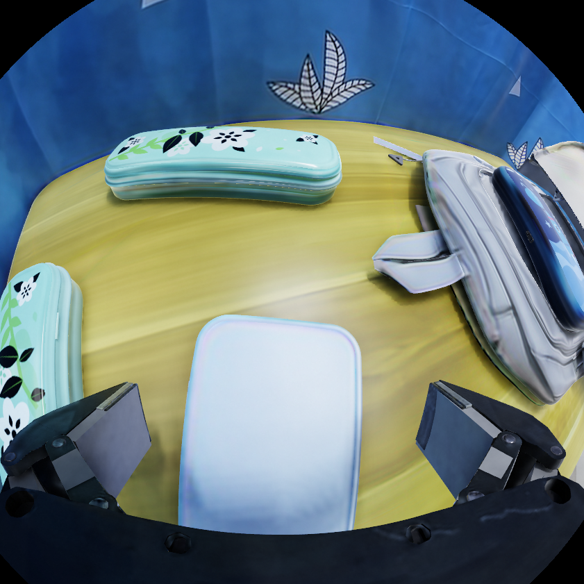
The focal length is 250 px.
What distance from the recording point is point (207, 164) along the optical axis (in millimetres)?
174

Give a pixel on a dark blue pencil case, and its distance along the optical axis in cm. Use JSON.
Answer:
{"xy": [545, 253], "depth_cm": 16.0}

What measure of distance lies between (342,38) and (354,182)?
0.688 ft

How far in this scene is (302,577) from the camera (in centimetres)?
1.2

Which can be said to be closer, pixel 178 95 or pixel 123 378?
pixel 123 378

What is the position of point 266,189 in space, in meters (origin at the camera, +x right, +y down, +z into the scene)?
(-0.020, -0.085, 0.196)

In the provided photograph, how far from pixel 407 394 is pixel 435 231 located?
14.9cm

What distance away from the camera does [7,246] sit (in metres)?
0.150

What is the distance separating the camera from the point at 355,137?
0.295 m

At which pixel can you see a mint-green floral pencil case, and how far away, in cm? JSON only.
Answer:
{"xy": [292, 173], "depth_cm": 18.3}

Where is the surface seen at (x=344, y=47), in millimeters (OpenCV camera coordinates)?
(71, -314, 212)

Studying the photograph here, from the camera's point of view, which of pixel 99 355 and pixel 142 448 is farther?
pixel 99 355

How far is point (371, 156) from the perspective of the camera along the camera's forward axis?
276 millimetres

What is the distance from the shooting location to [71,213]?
0.603ft

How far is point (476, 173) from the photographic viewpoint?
0.222 metres

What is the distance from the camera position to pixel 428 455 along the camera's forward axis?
0.070m

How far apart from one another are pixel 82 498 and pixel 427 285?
0.684 feet

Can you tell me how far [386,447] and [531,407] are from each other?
0.620 ft

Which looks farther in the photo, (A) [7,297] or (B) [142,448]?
(A) [7,297]
